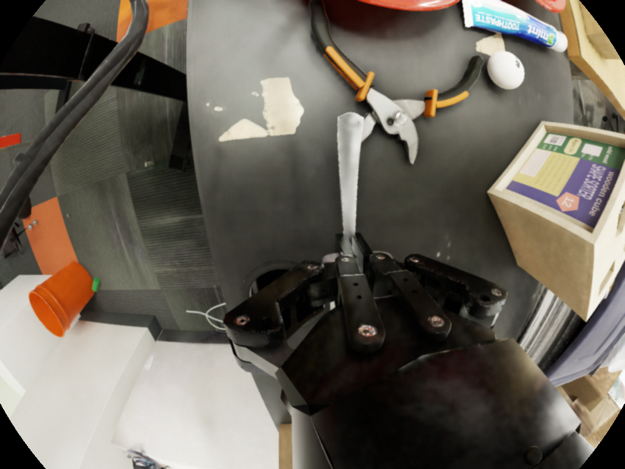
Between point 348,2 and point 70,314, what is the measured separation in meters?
1.605

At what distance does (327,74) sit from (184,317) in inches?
53.20

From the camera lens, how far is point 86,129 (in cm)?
73.2

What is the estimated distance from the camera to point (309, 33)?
0.497 feet

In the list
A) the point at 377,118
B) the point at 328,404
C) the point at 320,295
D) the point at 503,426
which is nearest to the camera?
the point at 503,426

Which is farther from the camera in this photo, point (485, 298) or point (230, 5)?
point (230, 5)

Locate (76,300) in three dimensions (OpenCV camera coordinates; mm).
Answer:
(-1299, 365, 864)

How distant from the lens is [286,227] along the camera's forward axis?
21.4 cm

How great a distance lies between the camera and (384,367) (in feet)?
0.214

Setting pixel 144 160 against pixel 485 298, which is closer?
pixel 485 298

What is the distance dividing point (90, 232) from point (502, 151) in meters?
1.570

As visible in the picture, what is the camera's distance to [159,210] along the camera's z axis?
92.6cm

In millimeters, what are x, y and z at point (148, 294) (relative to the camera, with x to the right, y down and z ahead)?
(-883, 321, 1088)

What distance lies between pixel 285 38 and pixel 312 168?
11.5 centimetres

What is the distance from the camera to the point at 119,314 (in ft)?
3.686

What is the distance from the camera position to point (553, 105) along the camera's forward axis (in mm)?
176

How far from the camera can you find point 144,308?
3.694ft
